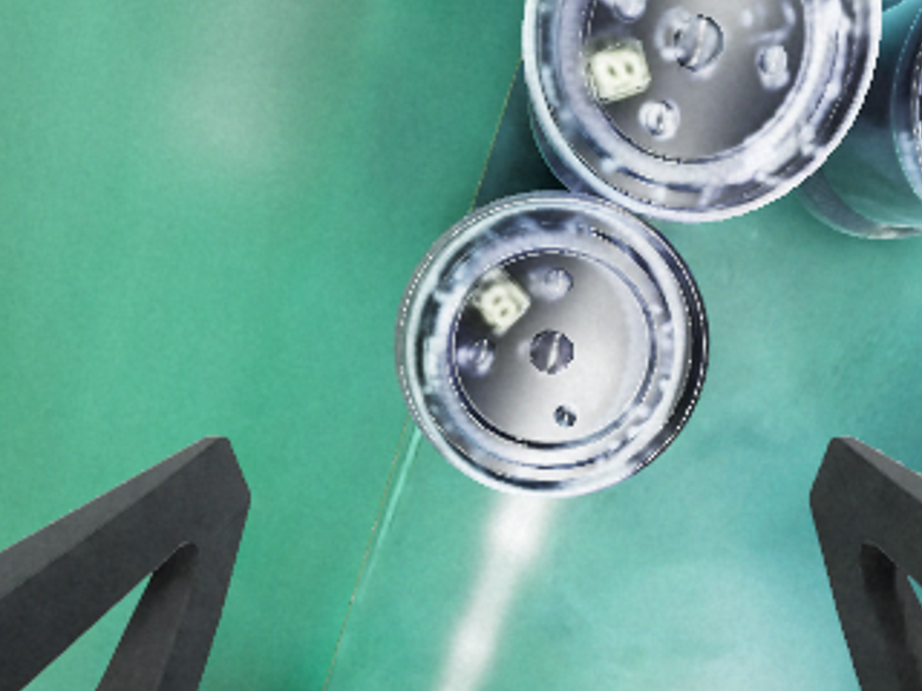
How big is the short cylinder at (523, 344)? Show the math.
Actual size ≈ 7.1 cm
Opposite edges: (394, 344), (708, 344)
Size in pixels = 708 - 394 = 314 px
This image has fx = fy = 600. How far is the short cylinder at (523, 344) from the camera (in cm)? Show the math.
Depth = focal length * actual size / size in pixels = 600 * 7.1 / 314 = 13.6 cm
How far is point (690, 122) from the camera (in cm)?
12.9
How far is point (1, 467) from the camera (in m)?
0.23
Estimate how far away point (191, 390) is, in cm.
21.9
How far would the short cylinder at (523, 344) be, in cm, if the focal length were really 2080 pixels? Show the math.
Depth = focal length * actual size / size in pixels = 2080 * 7.1 / 314 = 47.0 cm
